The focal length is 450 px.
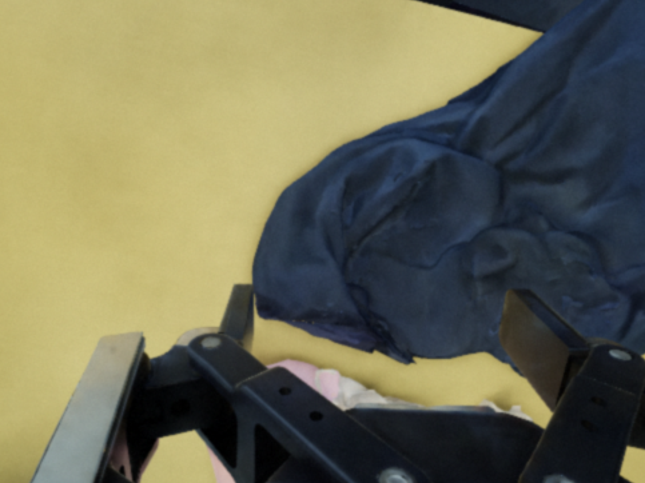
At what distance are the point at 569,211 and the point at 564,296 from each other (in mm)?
75

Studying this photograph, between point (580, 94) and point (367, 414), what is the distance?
379 millimetres

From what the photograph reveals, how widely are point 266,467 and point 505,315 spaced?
0.100 meters

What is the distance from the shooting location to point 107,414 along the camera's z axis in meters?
0.079

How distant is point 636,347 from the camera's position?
44.5 cm

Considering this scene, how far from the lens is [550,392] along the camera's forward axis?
0.428 ft

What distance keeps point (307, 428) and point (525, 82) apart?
371mm

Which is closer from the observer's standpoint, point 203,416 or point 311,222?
point 203,416

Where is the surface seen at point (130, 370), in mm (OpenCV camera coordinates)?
(-41, 27, 92)

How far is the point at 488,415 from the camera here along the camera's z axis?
0.095 metres

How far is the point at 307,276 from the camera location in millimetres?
397

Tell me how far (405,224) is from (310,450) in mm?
338

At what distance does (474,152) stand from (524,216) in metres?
0.070

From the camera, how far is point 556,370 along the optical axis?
0.420 ft

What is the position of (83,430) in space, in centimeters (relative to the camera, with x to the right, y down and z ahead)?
(-4.2, 3.3, 7.5)

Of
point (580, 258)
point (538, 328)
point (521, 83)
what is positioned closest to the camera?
point (538, 328)

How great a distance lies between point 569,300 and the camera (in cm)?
42.0

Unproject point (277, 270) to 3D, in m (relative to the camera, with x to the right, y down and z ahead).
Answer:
(-0.041, 0.026, 0.395)

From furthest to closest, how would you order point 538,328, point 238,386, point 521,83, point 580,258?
point 580,258 → point 521,83 → point 538,328 → point 238,386

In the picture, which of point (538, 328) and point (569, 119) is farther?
point (569, 119)

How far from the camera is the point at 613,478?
0.247 ft

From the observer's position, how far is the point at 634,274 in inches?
16.55

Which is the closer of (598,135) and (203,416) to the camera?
(203,416)
